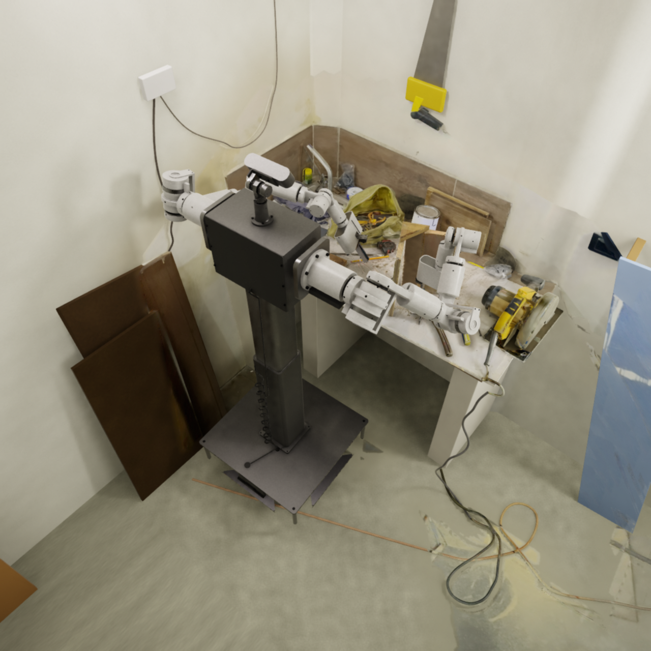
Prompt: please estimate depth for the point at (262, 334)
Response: 1.88 metres

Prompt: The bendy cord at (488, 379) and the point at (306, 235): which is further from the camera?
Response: the bendy cord at (488, 379)

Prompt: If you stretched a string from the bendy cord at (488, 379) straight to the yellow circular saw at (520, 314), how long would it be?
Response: 0.28 metres

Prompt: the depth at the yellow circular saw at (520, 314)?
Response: 1.95 metres

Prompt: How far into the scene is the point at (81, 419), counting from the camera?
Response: 2.30 metres

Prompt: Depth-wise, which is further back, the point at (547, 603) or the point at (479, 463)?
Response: the point at (479, 463)

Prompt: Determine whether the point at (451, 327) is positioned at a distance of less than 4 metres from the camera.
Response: yes

